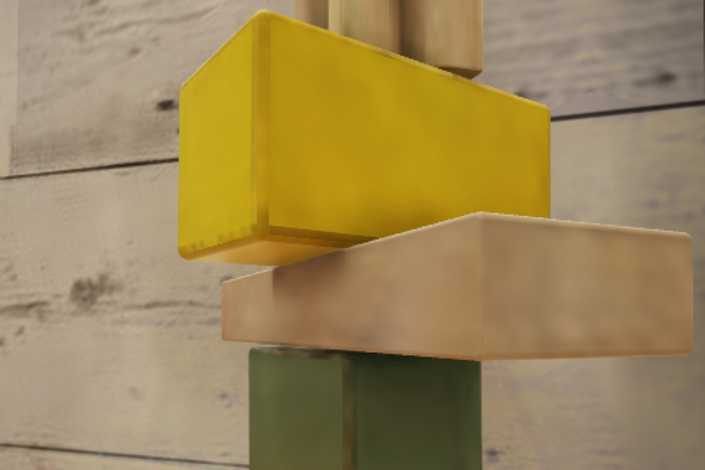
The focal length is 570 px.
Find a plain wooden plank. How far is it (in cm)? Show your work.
Location: (564, 313)
Endpoints: (457, 217), (457, 358)
Span in pixels = 358 - 217 = 141 px
Actual span: about 1.4 cm
Depth = focal length * actual span / span in pixels = 570 * 1.4 / 141 = 5.7 cm
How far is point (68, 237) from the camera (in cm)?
21.8
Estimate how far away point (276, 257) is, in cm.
8.9
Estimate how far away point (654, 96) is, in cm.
15.5
